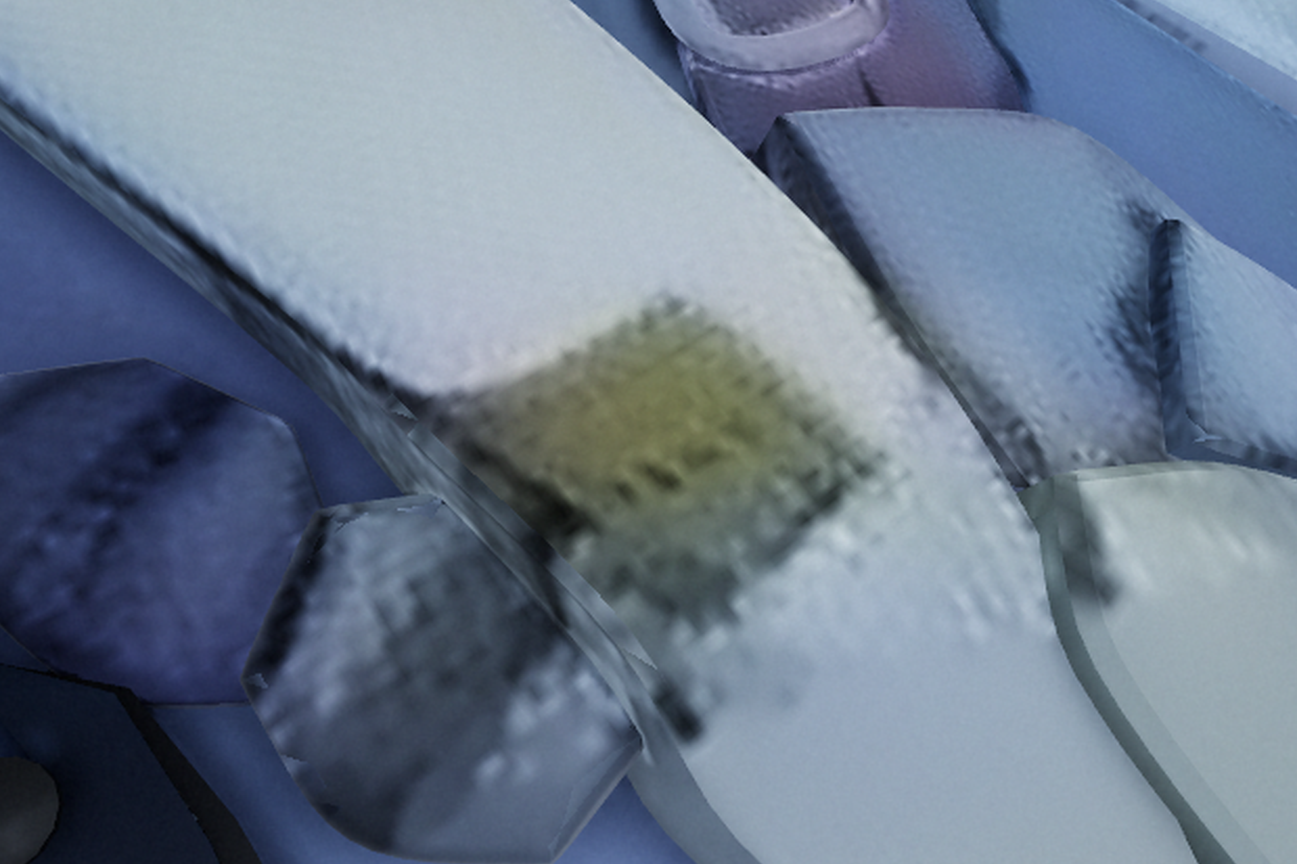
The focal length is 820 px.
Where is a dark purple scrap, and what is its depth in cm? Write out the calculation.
Position in the image: (53, 519)
Endpoints: (48, 667), (161, 364)
Span in pixels = √((161 - 48)² + (667 - 364)²) = 323 px
Physical span ≈ 3.3 cm
Distance = focal length · physical span / span in pixels = 820 · 3.3 / 323 = 8.4 cm
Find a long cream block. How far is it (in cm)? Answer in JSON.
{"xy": [844, 641], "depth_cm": 8.6}
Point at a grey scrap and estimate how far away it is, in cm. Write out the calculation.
Position in the image: (404, 706)
Endpoints: (291, 561), (564, 850)
Span in pixels = √((564 - 291)² + (850 - 561)²) = 398 px
Physical span ≈ 4.1 cm
Distance = focal length · physical span / span in pixels = 820 · 4.1 / 398 = 8.4 cm
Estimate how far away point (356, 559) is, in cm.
8.4
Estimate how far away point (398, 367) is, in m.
0.09
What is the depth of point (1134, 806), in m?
0.09
